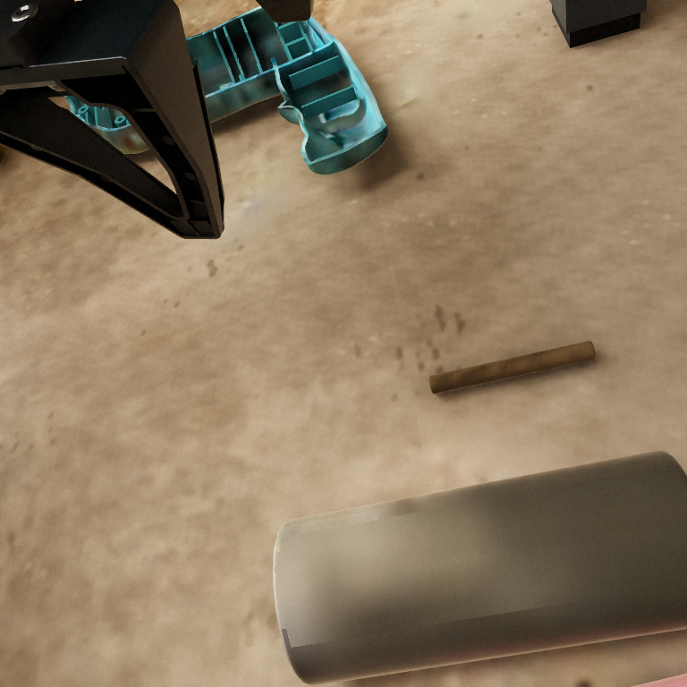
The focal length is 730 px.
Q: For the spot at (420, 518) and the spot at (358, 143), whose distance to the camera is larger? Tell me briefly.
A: The spot at (358, 143) is the farther one.
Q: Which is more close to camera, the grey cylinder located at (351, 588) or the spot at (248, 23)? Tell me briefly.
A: The grey cylinder located at (351, 588), I think.
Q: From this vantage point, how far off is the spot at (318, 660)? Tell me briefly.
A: Looks like 216 millimeters.
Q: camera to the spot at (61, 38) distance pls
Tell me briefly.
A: I'd estimate 141 millimeters.
